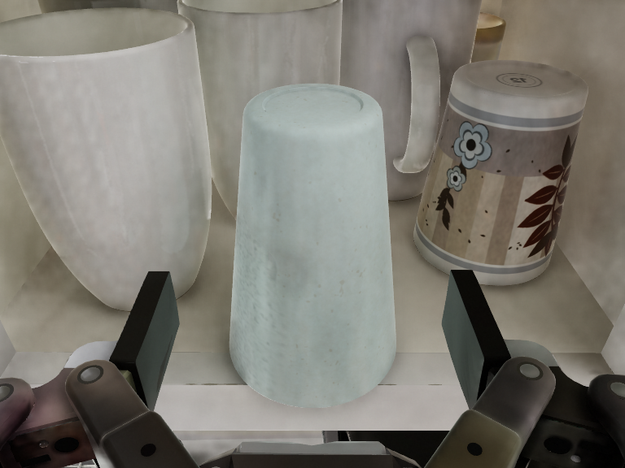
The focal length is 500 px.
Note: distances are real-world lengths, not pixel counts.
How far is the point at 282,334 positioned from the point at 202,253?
0.310ft

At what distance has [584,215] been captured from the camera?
302 mm

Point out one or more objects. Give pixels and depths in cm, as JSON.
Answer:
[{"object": "white cup", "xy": [127, 175], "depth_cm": 21.7}, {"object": "pale teal cup", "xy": [317, 297], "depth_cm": 20.1}]

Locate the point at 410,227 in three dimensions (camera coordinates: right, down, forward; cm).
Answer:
(7.0, -0.4, 35.2)

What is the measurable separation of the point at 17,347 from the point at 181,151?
0.14 meters

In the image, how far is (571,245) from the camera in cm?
31.7

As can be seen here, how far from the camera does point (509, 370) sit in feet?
0.37

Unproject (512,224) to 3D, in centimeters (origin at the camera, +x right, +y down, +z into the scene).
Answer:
(11.2, -0.5, 27.7)

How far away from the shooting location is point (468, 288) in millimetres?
144

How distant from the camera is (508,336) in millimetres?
267

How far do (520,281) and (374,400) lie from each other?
0.396 ft

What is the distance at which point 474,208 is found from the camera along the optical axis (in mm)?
280

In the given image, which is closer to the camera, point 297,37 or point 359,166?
point 359,166

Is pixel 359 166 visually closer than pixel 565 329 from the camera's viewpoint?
Yes

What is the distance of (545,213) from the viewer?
278 mm

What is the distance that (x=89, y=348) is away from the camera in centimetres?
12.7

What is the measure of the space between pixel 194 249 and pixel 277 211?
10.0 centimetres

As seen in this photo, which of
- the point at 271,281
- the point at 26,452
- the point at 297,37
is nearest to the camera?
the point at 26,452
